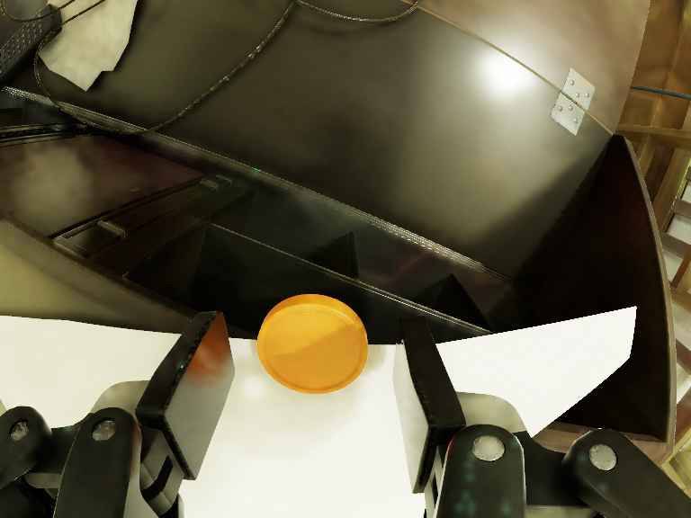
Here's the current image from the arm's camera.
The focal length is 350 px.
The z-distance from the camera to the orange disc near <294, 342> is 93 mm.
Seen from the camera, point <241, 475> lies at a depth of 124 mm.
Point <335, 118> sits 317 mm from the camera.
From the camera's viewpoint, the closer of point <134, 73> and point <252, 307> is point <252, 307>.
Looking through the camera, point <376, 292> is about 231 mm away.
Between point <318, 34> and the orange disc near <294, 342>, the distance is 310 mm.
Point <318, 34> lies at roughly 287 mm from the camera.
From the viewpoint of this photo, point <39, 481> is 34 mm away.
